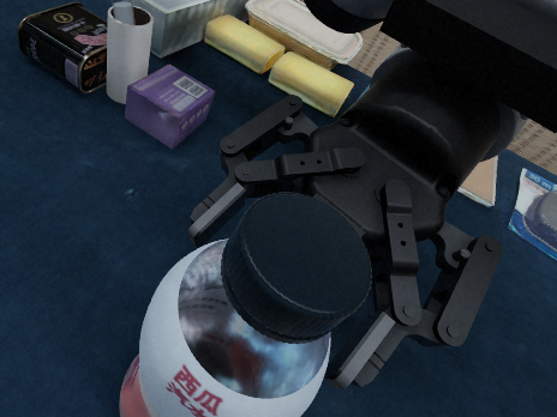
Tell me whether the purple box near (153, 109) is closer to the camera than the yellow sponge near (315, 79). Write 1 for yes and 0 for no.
1
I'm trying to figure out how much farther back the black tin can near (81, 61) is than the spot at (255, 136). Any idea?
12.9 centimeters
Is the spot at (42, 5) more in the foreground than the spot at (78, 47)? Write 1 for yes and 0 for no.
0
